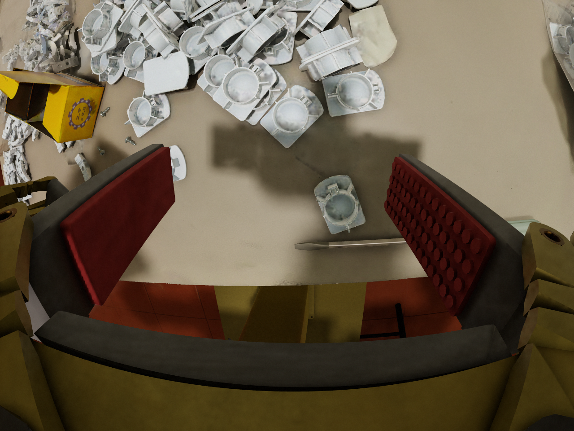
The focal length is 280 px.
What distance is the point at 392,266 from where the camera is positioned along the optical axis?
0.716 feet

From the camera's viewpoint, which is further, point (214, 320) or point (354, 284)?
point (214, 320)

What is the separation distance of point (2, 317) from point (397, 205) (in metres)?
0.10

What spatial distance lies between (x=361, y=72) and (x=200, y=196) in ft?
0.52

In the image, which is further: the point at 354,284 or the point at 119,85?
the point at 354,284

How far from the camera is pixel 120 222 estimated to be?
0.06m

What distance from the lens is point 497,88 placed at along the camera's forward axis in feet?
0.52

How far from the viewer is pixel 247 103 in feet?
0.57

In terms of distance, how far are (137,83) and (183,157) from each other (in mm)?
82

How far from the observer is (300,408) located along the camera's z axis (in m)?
0.02

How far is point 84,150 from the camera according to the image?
0.23m

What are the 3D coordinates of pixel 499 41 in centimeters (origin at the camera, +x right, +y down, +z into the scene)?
(17.1, -14.0, 14.5)

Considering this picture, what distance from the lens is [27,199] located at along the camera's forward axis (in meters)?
0.25

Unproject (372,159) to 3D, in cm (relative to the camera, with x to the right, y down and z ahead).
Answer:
(6.3, -4.1, 19.4)

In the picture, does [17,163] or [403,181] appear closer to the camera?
[403,181]

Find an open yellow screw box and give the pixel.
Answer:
(45,98)

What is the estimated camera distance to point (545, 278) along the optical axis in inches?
1.01
